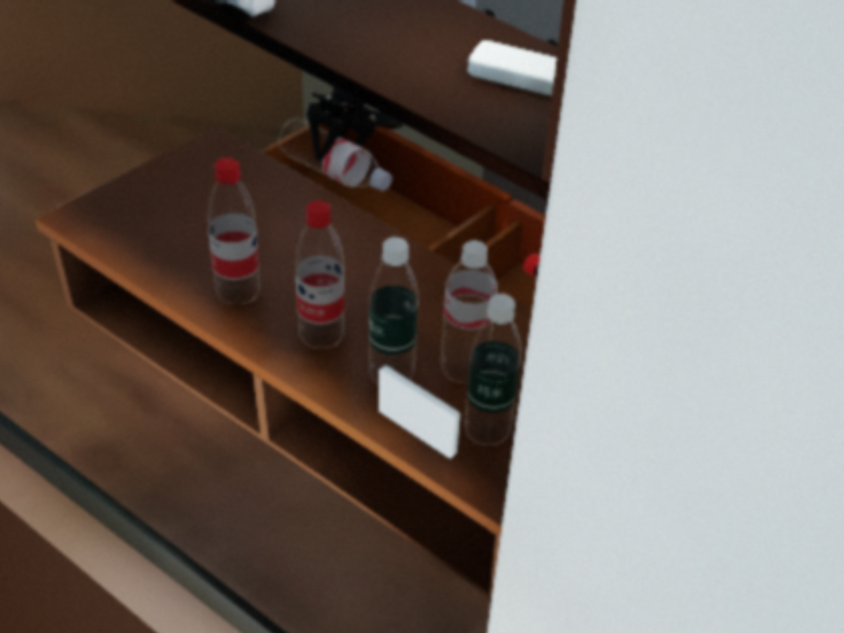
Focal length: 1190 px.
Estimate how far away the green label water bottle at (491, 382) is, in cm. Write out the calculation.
Actual size ≈ 6.2 cm
Edge pixels: (467, 380), (517, 385)
Size in pixels = sqrt((517 - 467)^2 + (385 - 380)^2) = 50 px
Distance = focal length * actual size / size in pixels = 1190 * 6.2 / 50 = 147.6 cm
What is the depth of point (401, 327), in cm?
151.5
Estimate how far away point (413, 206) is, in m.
2.115
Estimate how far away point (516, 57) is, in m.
1.210
